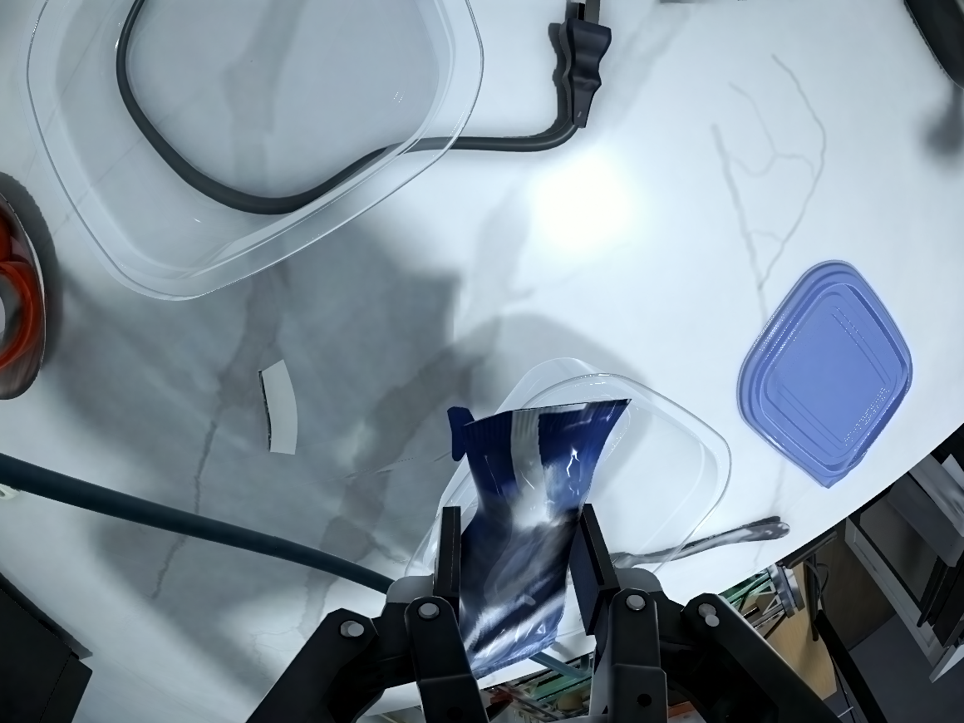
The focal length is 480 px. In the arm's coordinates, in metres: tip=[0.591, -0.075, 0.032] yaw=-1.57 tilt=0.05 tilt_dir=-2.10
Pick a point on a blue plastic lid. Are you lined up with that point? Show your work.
Blue plastic lid: pixel (853, 381)
Going straight down, the gripper lands at: (499, 440)
Offset right in the image: about 0.243 m
Offset up in the image: about 0.005 m
Image right, in the arm's axes = (cos(yaw), sin(yaw)) = (cos(-1.57), sin(-1.57)) = (0.001, -1.000)
Image up, in the arm's axes = (-sin(yaw), cos(yaw)) = (1.000, 0.001)
Move = offset right * image right + offset up * image up = 0.243 * (0.001, -1.000) + 0.005 * (1.000, 0.001) = (0.005, -0.243) m
Target = tip + move = (0.591, -0.075) + (0.005, -0.243) = (0.596, -0.318) m
Distance to move = sqrt(0.005^2 + (-0.243)^2) = 0.243 m
Lined up (within 0.02 m)? 0.243 >= 0.02, so no
